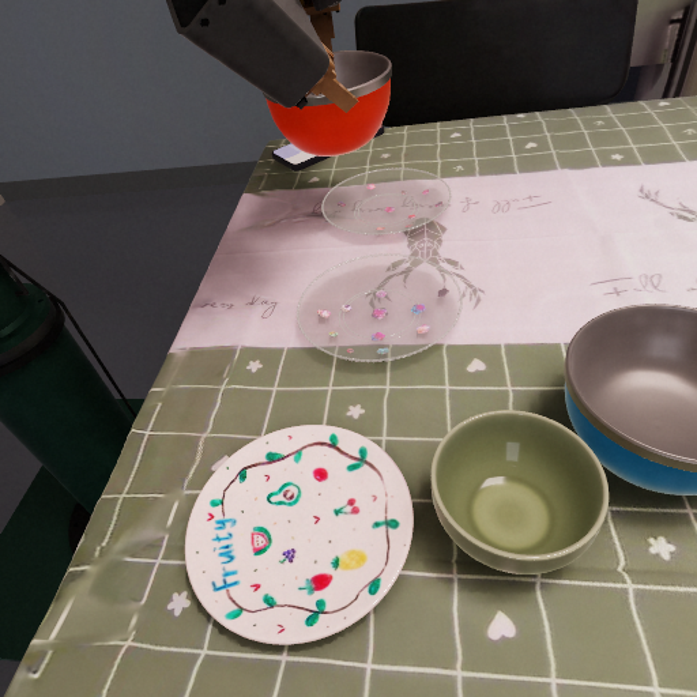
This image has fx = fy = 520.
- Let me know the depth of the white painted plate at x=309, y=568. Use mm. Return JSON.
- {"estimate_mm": 308}
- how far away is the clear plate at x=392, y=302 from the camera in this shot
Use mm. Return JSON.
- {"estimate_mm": 473}
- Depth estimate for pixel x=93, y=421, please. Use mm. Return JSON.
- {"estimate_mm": 708}
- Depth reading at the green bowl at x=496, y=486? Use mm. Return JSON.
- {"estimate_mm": 327}
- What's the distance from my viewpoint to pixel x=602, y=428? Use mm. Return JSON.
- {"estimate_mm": 283}
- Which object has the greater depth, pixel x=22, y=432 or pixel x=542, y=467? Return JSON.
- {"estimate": "pixel x=22, y=432"}
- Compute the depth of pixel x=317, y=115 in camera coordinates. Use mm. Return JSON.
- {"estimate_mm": 457}
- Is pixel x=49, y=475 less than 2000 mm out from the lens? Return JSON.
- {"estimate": true}
